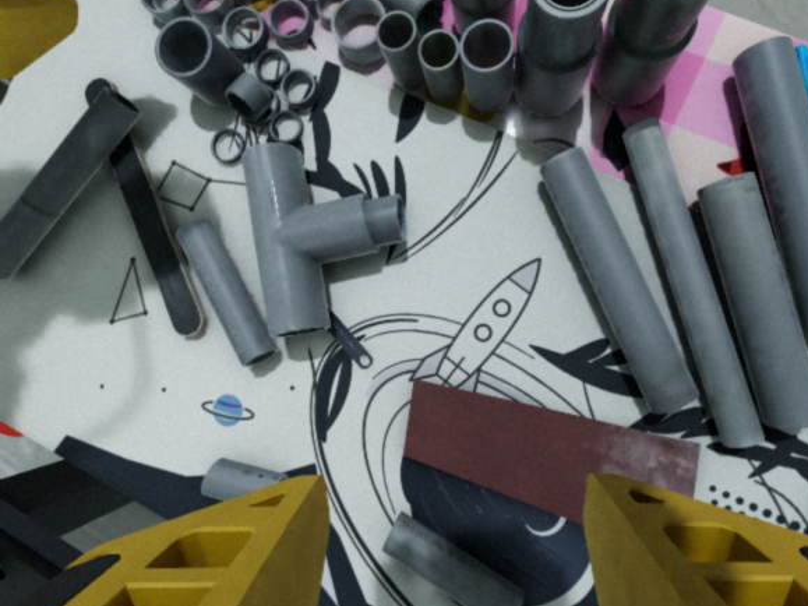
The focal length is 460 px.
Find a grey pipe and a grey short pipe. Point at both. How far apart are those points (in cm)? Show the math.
Grey pipe: pixel (211, 260), depth: about 26.5 cm
Grey short pipe: pixel (405, 549), depth: about 24.2 cm
Difference in the image plane: about 19.2 cm
Depth difference = 26.5 - 24.2 = 2.3 cm
Straight-line distance = sqrt(difference in the image plane^2 + depth difference^2) = sqrt(19.2^2 + 2.3^2) = 19.3 cm
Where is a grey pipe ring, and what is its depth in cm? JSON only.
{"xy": [342, 20], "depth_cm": 27.7}
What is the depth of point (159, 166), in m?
0.295
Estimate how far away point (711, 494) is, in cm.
24.6
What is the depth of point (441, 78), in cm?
24.8
